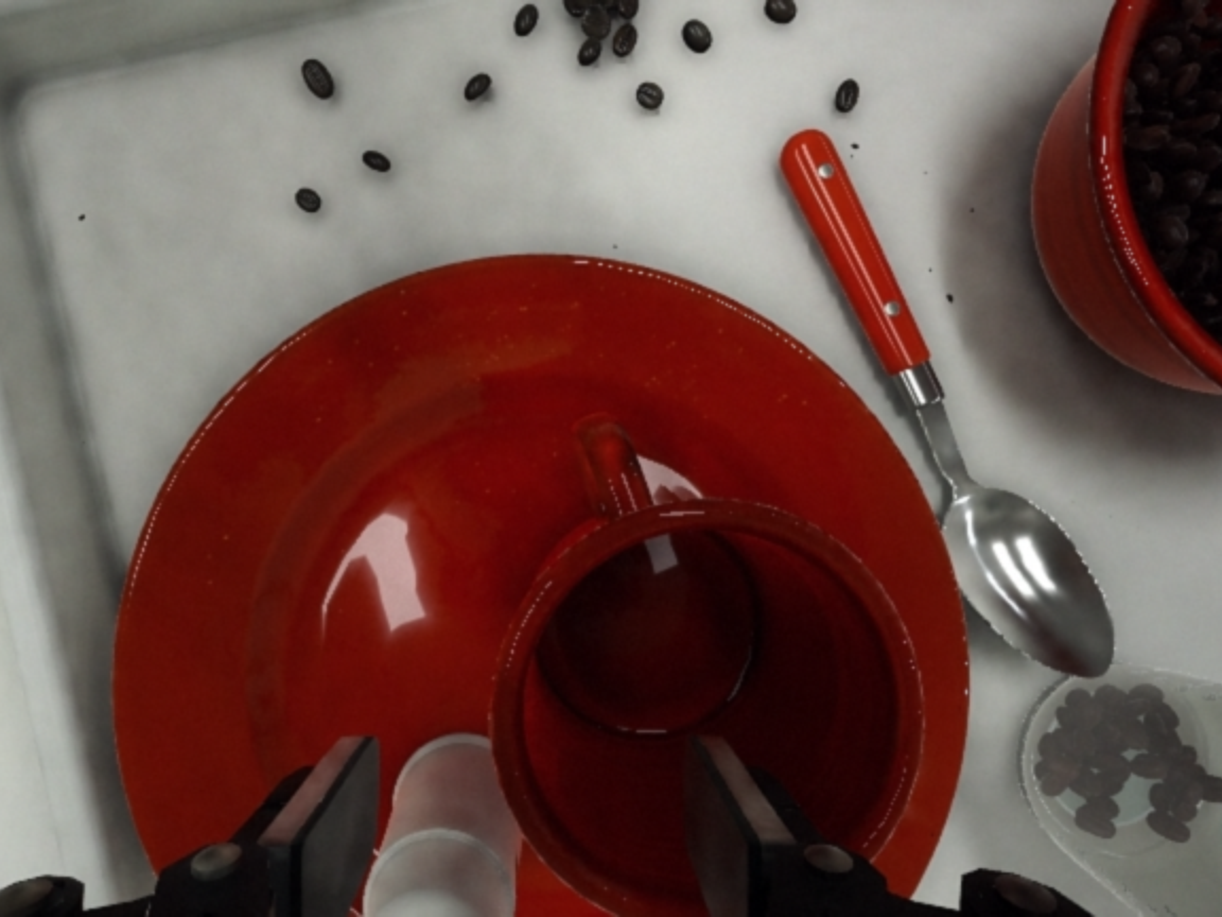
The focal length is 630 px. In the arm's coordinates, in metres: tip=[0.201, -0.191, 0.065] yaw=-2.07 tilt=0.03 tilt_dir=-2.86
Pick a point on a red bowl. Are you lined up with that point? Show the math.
Red bowl: at (1100, 249)
Where the gripper would land: (534, 652)
Offset right in the image ≈ 0.162 m
Offset up in the image ≈ 0.123 m
Image right, in the arm's axes = (cos(yaw), sin(yaw)) = (cos(-2.07), sin(-2.07)) = (-0.479, -0.878)
Image up, in the arm's axes = (-sin(yaw), cos(yaw)) = (0.878, -0.479)
Move = offset right · image right + offset up · image up = 0.162 · (-0.479, -0.878) + 0.123 · (0.878, -0.479) = (0.030, -0.201) m
Target = tip + move = (0.201, -0.191) + (0.030, -0.201) = (0.231, -0.392) m
Length of the move = √(0.030² + (-0.201)²) = 0.203 m
Lined up (within 0.02 m)? 0.203 ≥ 0.02, so no
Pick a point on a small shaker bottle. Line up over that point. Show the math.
Small shaker bottle: at (435, 797)
Where the gripper would land: (534, 652)
Offset right in the image ≈ -0.027 m
Offset up in the image ≈ -0.030 m
Image right, in the arm's axes = (cos(yaw), sin(yaw)) = (cos(-2.07), sin(-2.07)) = (-0.479, -0.878)
Image up, in the arm's axes = (-sin(yaw), cos(yaw)) = (0.878, -0.479)
Move = offset right · image right + offset up · image up = -0.027 · (-0.479, -0.878) + (-0.030) · (0.878, -0.479) = (-0.013, 0.038) m
Target = tip + move = (0.201, -0.191) + (-0.013, 0.038) = (0.188, -0.153) m
Length of the move = √((-0.013)² + 0.038²) = 0.040 m
Lined up before moving (within 0.02 m)? 0.040 ≥ 0.02, so no
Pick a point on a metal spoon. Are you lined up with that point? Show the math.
Metal spoon: at (1051, 586)
Where the gripper would land: (534, 652)
Offset right in the image ≈ 0.170 m
Offset up in the image ≈ 0.021 m
Image right, in the arm's axes = (cos(yaw), sin(yaw)) = (cos(-2.07), sin(-2.07)) = (-0.479, -0.878)
Image up, in the arm's axes = (-sin(yaw), cos(yaw)) = (0.878, -0.479)
Move = offset right · image right + offset up · image up = 0.170 · (-0.479, -0.878) + 0.021 · (0.878, -0.479) = (-0.063, -0.159) m
Target = tip + move = (0.201, -0.191) + (-0.063, -0.159) = (0.138, -0.350) m
Length of the move = √((-0.063)² + (-0.159)²) = 0.171 m
Lined up (within 0.02 m)? 0.171 ≥ 0.02, so no
